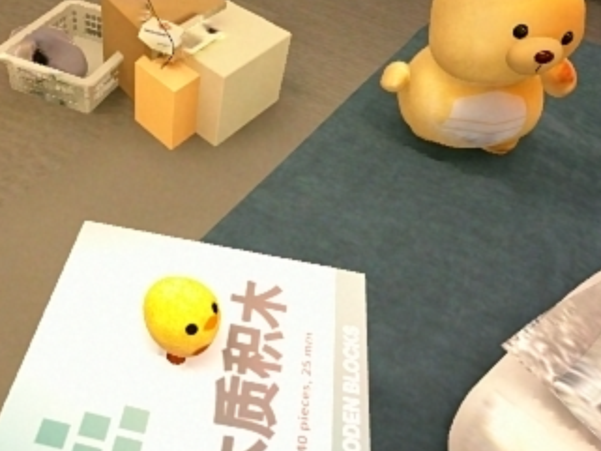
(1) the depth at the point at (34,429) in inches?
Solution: 9.0 in
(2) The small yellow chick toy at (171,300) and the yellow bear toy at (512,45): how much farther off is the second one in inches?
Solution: 8.9 in
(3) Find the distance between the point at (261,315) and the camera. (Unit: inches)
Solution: 11.8 in
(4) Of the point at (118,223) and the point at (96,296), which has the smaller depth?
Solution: the point at (96,296)
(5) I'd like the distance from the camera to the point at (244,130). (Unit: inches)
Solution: 72.4 in
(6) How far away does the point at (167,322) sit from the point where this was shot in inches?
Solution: 9.9 in
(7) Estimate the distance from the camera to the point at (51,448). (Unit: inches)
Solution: 8.9 in
